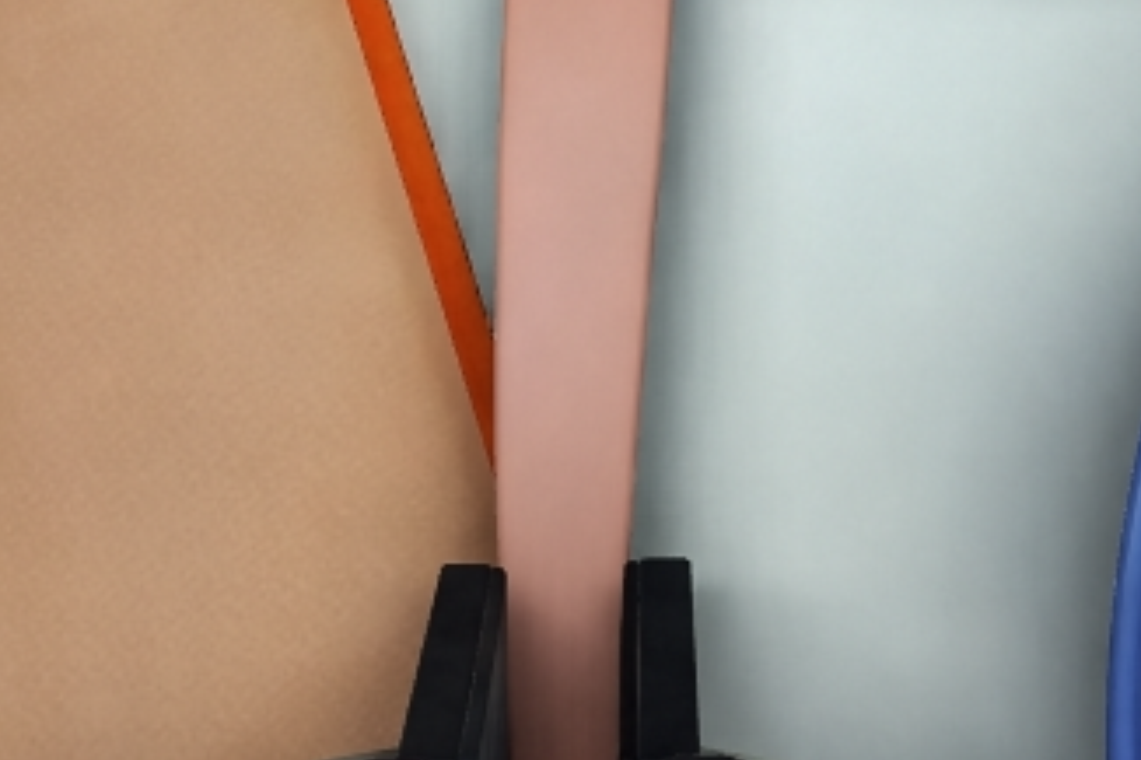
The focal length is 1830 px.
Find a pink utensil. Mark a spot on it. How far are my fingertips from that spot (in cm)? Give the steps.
Where the fingertips would meet: at (561, 674), depth ≈ 19.7 cm
Pink utensil: at (586, 411), depth ≈ 19.5 cm
Forward = object depth - fingertip depth = 19.5 - 19.7 = -0.2 cm
Right of the fingertips ≈ 0.3 cm
Down from the fingertips ≈ -2.8 cm
Distance = sqrt(forward^2 + right^2 + down^2) = sqrt((-0.2)^2 + 0.3^2 + (-2.8)^2) = 2.8 cm
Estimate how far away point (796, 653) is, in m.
0.209
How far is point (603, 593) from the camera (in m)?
0.192
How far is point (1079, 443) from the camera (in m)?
0.212
